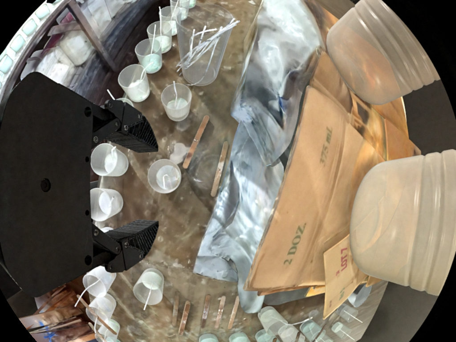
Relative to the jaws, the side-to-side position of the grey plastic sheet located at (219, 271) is 6cm right.
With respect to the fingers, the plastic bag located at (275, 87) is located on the right.
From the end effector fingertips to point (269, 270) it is 18cm.
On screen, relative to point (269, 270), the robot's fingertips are higher.
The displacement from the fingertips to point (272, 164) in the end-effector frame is 16cm right, 4cm up and 12cm forward.
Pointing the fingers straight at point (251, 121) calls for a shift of 13cm right and 13cm up.
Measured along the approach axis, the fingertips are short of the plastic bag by 6cm.
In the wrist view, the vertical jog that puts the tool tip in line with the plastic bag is 15cm up.
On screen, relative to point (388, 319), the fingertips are higher.
